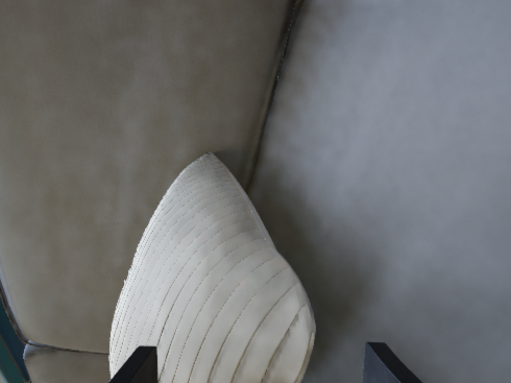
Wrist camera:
After a 8 cm push forward along its pointing axis, is the end effector still shy of the point at (4, 27)?
[A] Yes
[B] No

A

how far is the point at (4, 27) off the gripper centerline, left or right?
[A] right 29.1 cm
[B] left 29.1 cm

B

Lateral offset direction of the point at (40, 70) relative to the TCP: left or right?
[A] left
[B] right

A

